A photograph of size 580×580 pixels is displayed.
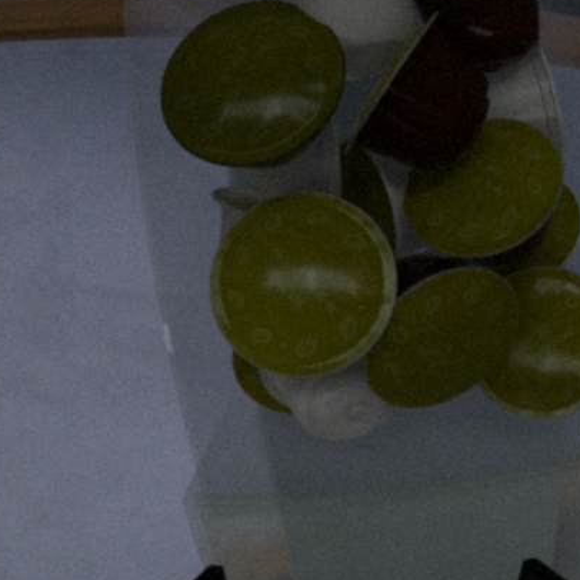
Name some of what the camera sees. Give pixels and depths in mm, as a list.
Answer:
- green-lidded pod (277,293): 157 mm

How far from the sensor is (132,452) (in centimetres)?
28.1

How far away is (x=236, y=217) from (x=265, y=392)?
0.232 ft

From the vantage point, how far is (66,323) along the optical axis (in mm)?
266

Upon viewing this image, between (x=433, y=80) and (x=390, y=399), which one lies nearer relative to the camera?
(x=433, y=80)

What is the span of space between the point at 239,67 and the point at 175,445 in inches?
7.88

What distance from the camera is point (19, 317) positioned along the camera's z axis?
0.882ft

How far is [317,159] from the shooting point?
0.578 ft

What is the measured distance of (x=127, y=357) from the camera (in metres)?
0.266

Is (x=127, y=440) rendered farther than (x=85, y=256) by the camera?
Yes

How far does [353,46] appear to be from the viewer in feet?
0.484

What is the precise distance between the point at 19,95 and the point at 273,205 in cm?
16.7

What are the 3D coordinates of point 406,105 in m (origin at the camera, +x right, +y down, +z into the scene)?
(0.033, -0.053, 0.147)

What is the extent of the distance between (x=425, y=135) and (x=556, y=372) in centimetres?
9.4

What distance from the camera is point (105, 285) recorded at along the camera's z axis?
257mm

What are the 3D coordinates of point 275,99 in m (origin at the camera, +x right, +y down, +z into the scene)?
(-0.005, -0.052, 0.142)

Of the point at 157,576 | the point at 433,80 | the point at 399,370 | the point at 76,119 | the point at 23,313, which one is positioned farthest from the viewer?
the point at 157,576

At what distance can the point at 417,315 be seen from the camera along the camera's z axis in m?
0.158
